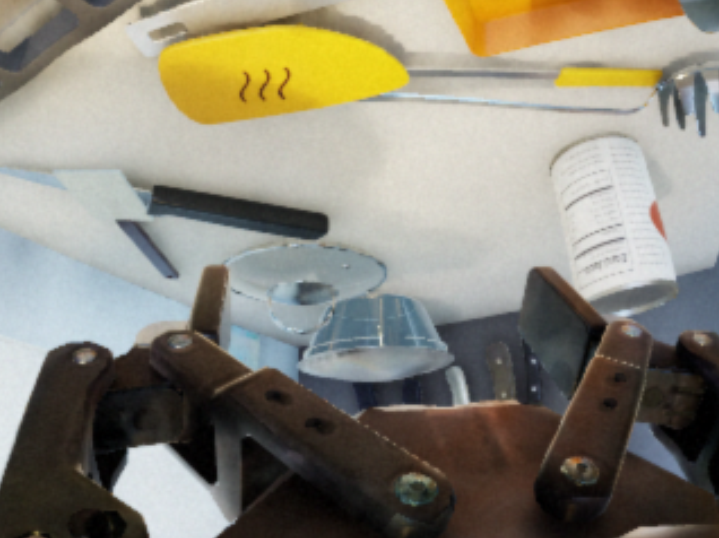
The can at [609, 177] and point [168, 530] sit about 0.588 metres from each other.
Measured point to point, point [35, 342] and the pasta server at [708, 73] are 0.571 metres apart.
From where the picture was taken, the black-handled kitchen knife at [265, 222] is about 0.440 metres away.
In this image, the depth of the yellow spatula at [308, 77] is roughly 0.275 metres.
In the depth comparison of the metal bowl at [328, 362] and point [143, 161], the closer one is point [143, 161].
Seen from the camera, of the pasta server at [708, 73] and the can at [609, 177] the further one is the can.
